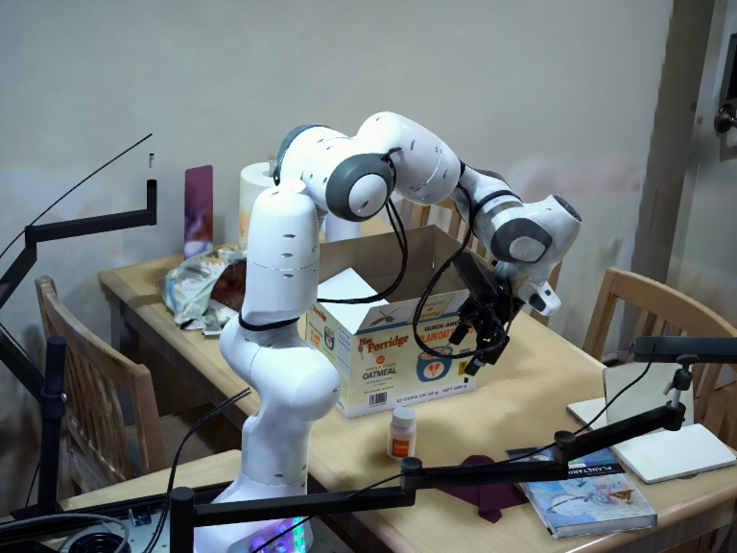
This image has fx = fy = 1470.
Compared with the purple strip at pixel 202,178, is the pill bottle at pixel 398,448 farther from the camera? Answer in JSON.
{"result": false}
Compared with the spot at pixel 29,264, is the spot at pixel 113,261 farther from the camera? Answer in JSON.
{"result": true}
Compared with the spot at pixel 546,452, is the spot at pixel 11,457 farther from the camera? Answer in JSON.
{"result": true}
Compared with the spot at pixel 388,485, is the spot at pixel 120,26 farther from the camera? Answer in JSON.
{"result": true}
Need depth of the spot at pixel 40,29 from the camera. (Unit: feet) Answer in JSON.
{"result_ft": 10.1}
How distant is the spot at pixel 29,264 from the purple strip at pixel 202,178? (Unit: feet) Answer in JSON.
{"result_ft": 1.8}
dist the pill bottle at pixel 398,448 to the spot at pixel 11,457? (Unit: feet) Answer in JSON.
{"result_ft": 3.8}
